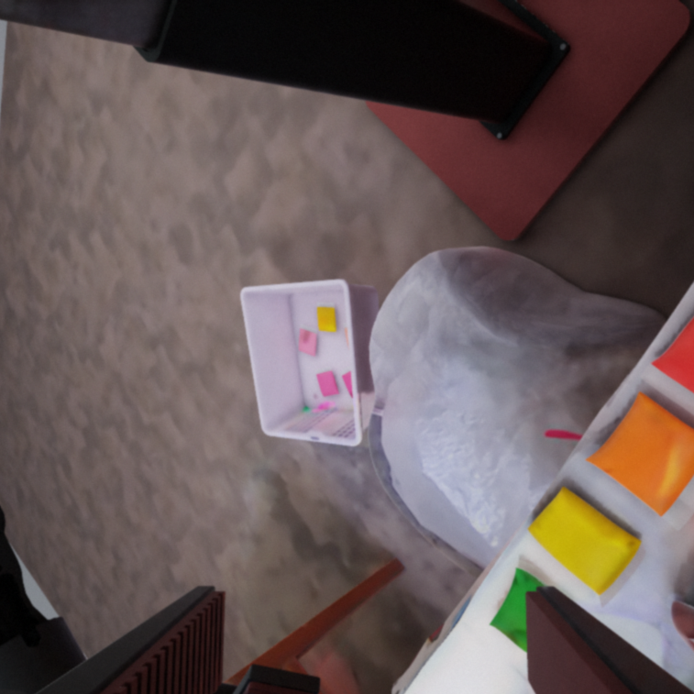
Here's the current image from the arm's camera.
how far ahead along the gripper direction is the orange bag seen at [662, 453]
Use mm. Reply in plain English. Along the tool axis, the orange bag seen at [662, 453] sits beyond the tool tip by 197 mm.
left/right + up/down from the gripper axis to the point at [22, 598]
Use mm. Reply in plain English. To center the point at [22, 598] on the tool axis, the gripper moves 278 mm left and 77 mm down.
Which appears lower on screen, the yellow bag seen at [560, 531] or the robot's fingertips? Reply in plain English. The robot's fingertips are lower in the image.
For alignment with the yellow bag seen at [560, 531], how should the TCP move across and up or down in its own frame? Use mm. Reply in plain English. To center the yellow bag seen at [560, 531] on the tool axis, the gripper moves 118 mm right and 17 mm down.
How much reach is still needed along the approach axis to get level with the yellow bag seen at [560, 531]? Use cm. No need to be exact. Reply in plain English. Moving straight along its axis, the tool tip reaches the level of the yellow bag seen at [560, 531] after 26 cm.
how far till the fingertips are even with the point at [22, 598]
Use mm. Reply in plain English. The approach-axis offset between the TCP and the point at [22, 598] is 323 mm.
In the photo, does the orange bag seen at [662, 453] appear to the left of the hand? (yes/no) No
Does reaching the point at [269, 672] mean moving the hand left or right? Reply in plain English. Relative to my fingers, the point at [269, 672] is on my left.
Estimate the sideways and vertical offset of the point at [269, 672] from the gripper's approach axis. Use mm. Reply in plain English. Aligning the claw with the point at [269, 672] in gripper coordinates takes 34 mm left and 25 mm down.
